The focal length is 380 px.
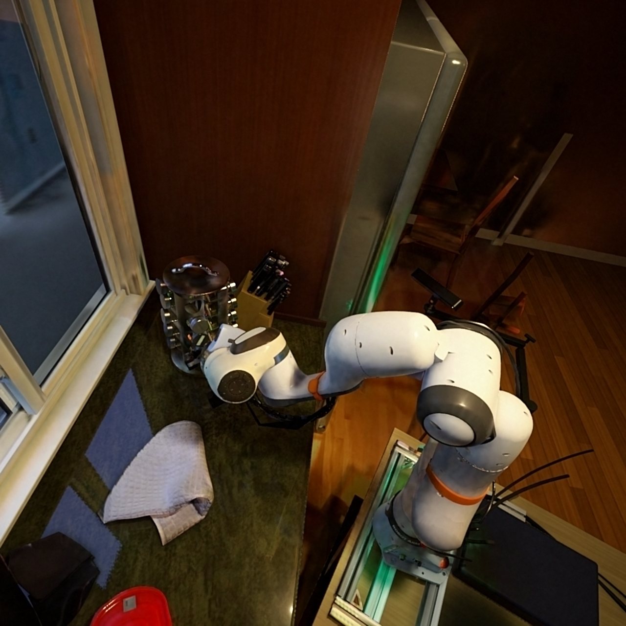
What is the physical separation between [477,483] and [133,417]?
2.863 feet

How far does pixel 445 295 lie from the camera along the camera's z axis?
1076 millimetres

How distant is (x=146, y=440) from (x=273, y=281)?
553 millimetres

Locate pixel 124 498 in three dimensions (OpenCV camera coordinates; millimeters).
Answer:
(-425, 419, 859)

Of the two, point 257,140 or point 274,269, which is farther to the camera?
point 274,269

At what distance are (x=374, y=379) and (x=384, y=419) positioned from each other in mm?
274

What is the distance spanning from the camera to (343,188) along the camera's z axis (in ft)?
3.29

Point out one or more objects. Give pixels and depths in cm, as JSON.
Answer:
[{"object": "spice rack", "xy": [179, 277], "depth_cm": 98.0}, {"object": "towel", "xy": [184, 500], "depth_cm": 86.2}]

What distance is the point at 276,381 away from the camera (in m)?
0.78

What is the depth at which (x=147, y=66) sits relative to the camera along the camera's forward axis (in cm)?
84.7

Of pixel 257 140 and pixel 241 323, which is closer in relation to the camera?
pixel 257 140

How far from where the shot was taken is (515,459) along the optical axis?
7.107ft

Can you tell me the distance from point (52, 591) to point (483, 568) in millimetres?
996

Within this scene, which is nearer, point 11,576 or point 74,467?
point 11,576

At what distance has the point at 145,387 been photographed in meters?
1.12

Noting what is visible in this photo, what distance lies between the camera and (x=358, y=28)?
759mm

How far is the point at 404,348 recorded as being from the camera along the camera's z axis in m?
0.56

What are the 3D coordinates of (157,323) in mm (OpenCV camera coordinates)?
(-526, 34, 1284)
